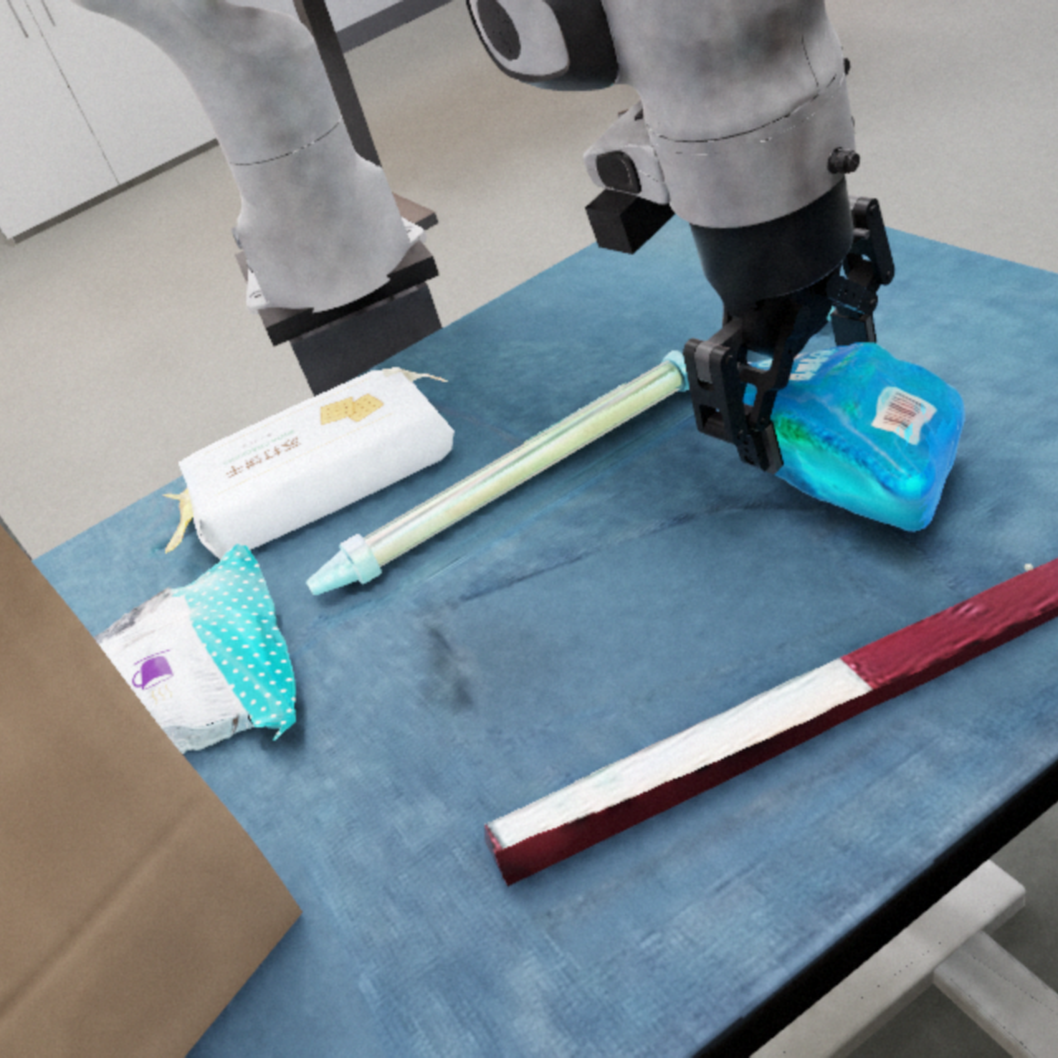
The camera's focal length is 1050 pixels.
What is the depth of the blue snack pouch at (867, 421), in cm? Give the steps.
Actual size: about 8.8 cm
Edge pixels: (835, 505), (893, 355)
Size in the image = sqrt((893 - 835)^2 + (505 - 355)^2) = 161 px
Distance from the camera = focal length * actual size / size in the image = 1050 * 8.8 / 161 = 57.4 cm
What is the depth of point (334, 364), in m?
1.002
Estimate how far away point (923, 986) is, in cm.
106.7
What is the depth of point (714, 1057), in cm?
41.5
